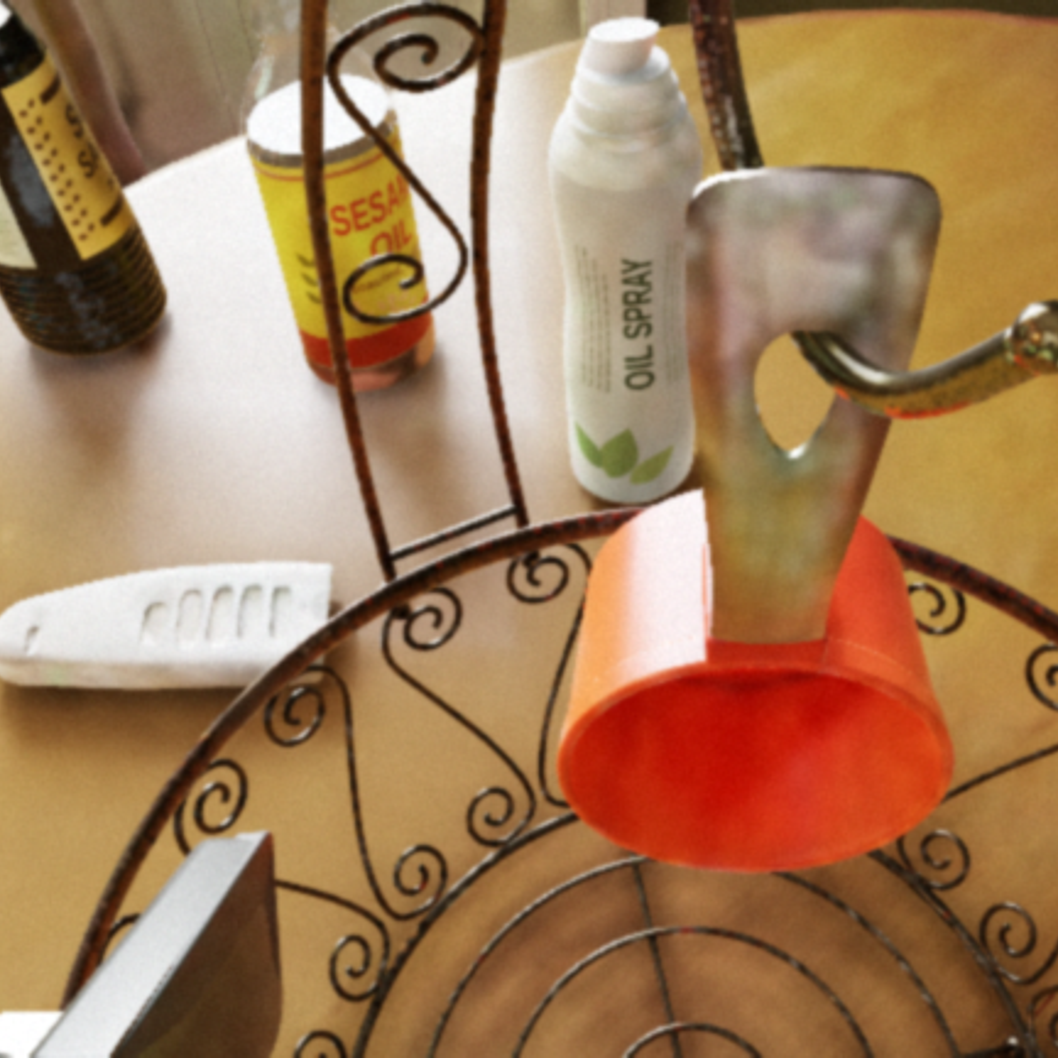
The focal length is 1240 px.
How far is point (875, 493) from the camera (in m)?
0.533
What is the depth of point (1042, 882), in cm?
42.3
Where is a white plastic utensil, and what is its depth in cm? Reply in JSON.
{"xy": [138, 613], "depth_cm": 46.8}
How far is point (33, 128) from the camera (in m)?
0.502
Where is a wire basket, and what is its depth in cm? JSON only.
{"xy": [527, 540], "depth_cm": 37.2}
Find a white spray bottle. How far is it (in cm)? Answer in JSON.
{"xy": [623, 187], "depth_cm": 40.2}
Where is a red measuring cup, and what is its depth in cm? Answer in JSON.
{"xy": [841, 738], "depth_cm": 19.7}
